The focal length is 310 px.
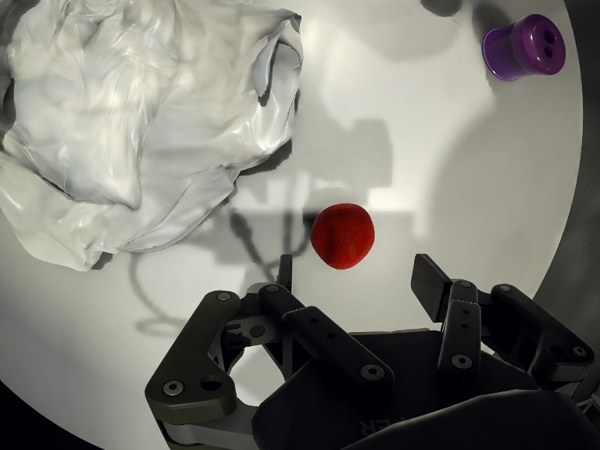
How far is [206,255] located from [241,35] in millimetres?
167

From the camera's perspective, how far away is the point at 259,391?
0.962 ft

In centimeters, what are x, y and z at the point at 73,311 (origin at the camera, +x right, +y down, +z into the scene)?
(-24.5, 9.3, 26.7)

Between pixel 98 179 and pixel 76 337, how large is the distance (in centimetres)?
19.9

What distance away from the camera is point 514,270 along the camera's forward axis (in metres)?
0.254

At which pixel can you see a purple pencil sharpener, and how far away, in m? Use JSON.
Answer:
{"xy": [495, 58], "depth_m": 0.183}

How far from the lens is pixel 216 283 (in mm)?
254

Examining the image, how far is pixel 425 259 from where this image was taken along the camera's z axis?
0.493ft

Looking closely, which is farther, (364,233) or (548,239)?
(548,239)

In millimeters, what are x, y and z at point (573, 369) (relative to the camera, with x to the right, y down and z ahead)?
(87, 46, 64)

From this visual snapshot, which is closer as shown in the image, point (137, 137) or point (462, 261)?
point (137, 137)

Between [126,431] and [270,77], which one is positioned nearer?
[270,77]

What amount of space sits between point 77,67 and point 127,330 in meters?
0.251

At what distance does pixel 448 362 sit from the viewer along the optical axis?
7.0 centimetres

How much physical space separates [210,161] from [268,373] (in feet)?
0.702

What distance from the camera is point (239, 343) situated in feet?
0.370

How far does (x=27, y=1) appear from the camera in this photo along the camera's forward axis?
0.162 m

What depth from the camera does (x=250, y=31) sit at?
15.0 cm
